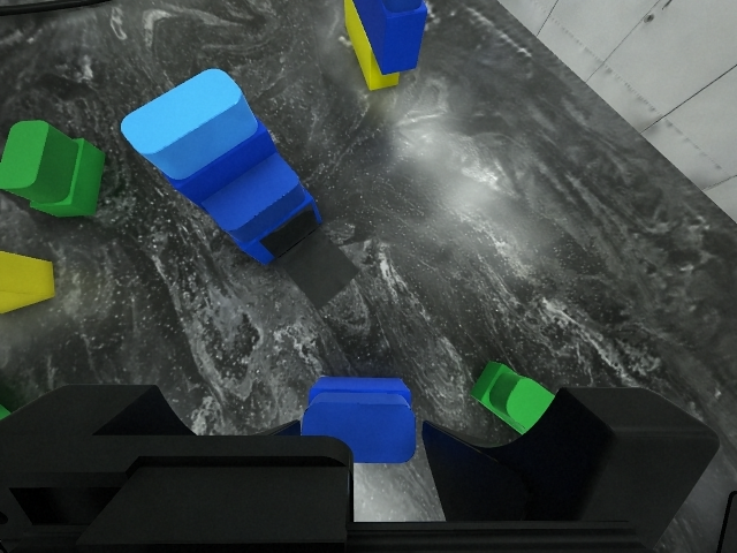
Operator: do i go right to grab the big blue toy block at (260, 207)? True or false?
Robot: false
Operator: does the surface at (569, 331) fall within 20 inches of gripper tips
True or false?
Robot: true
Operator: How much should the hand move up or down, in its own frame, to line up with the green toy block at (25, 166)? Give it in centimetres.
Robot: up 15.4 centimetres
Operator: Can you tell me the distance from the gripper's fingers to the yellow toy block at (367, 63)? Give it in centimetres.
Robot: 30.8 centimetres
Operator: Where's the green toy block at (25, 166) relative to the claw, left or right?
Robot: left
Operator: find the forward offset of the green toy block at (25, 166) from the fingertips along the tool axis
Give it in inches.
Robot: 3.4 inches
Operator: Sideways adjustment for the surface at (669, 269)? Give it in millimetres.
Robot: right 275 millimetres
